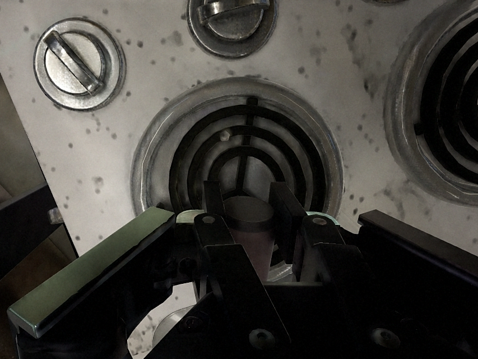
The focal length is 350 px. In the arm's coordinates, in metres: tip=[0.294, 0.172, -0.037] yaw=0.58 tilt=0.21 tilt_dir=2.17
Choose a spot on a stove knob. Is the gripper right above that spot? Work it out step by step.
Stove knob: at (83, 67)
Spot straight below the gripper: (229, 177)
Error right in the image: about -0.085 m
Error up in the image: about 0.062 m
Image right, in the arm's axes = (cos(yaw), sin(yaw)) = (cos(0.58), sin(0.58)) = (0.836, 0.548)
Image up, in the arm's axes = (-sin(yaw), cos(yaw)) = (-0.548, 0.836)
Move = error right * image right + error up * image up = -0.085 * (0.836, 0.548) + 0.062 * (-0.548, 0.836) = (-0.105, 0.005) m
New position = tip + move = (0.294, 0.172) + (-0.105, 0.005) = (0.189, 0.177) m
Length of the move = sqrt((-0.105)^2 + 0.005^2) = 0.105 m
Lined up (within 0.02 m)? 0.105 >= 0.02, so no
